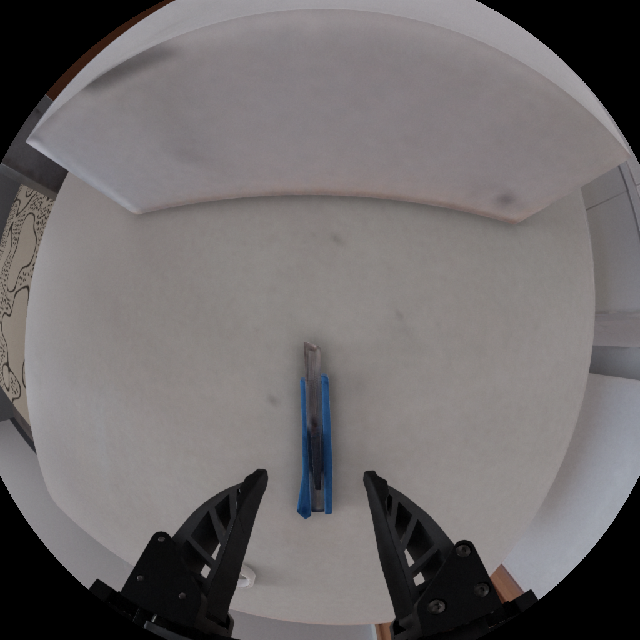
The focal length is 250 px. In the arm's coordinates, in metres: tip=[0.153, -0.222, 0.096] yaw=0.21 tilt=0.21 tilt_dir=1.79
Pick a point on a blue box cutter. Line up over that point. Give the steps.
Blue box cutter: pixel (319, 395)
Spot straight below the gripper: (312, 459)
Gap right in the image ≈ 0.004 m
Gap up in the image ≈ 0.042 m
Image right, in the arm's axes = (cos(yaw), sin(yaw)) = (cos(0.21), sin(0.21)) = (0.978, 0.208)
Image up, in the arm's axes = (-sin(yaw), cos(yaw)) = (-0.208, 0.978)
Move = gap right × image right + gap up × image up = 0.004 × (0.978, 0.208) + 0.042 × (-0.208, 0.978) = (-0.005, 0.042) m
Target = tip + move = (0.153, -0.222) + (-0.005, 0.042) = (0.148, -0.180) m
Distance to move = √((-0.005)² + 0.042²) = 0.042 m
Lined up to begin with (within 0.02 m)? 0.042 ≥ 0.02, so no
